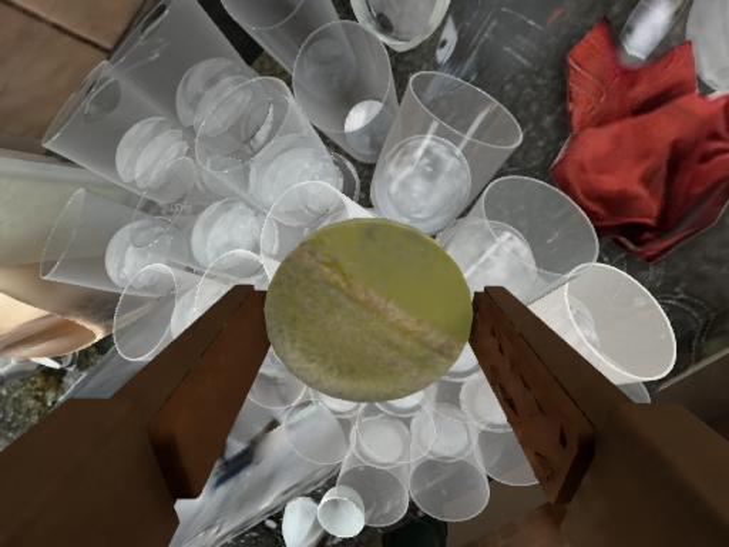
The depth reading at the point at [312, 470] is 50.0cm.
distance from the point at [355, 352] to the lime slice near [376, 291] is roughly 1.5cm
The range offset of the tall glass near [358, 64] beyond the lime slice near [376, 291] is 18.7cm.
